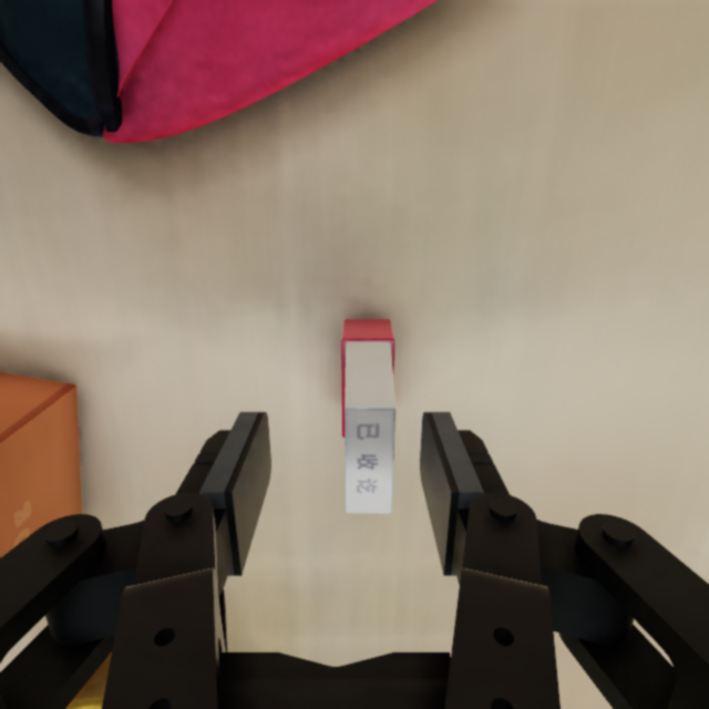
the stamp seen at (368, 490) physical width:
13 mm
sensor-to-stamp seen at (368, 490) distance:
126 mm
